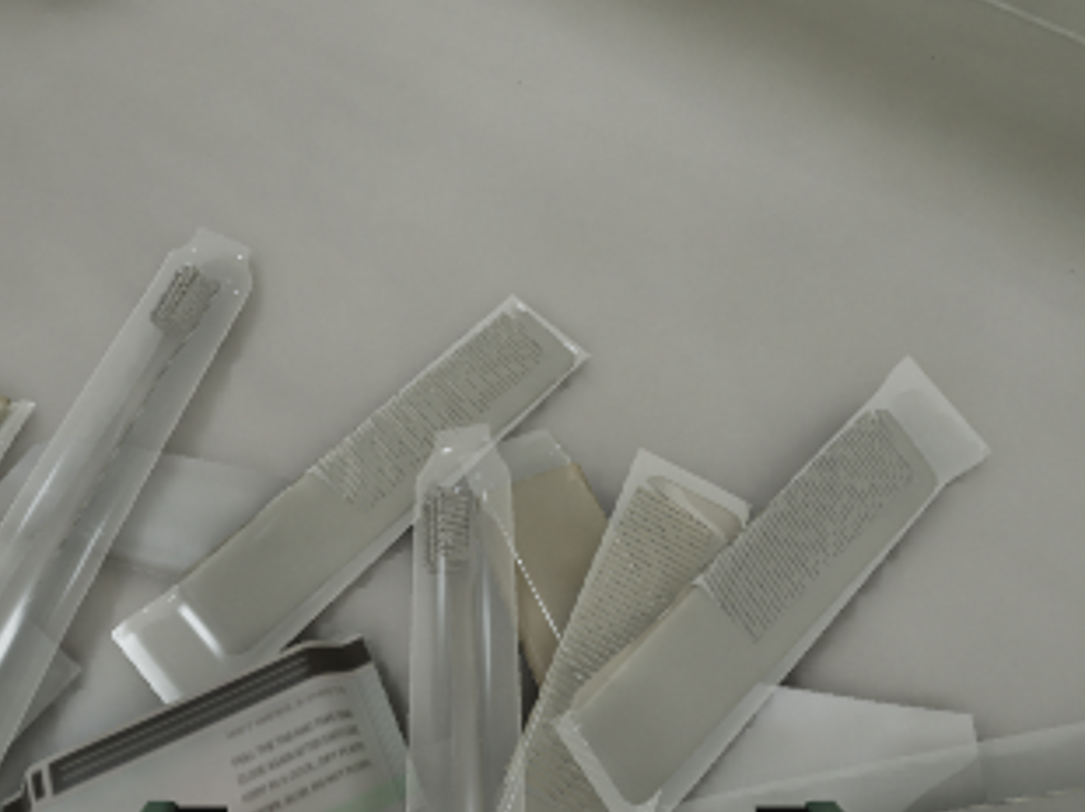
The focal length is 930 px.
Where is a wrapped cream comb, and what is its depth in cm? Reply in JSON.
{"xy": [225, 631], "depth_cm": 24.3}
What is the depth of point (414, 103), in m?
0.371
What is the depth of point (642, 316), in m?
0.312
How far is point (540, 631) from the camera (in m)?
0.245
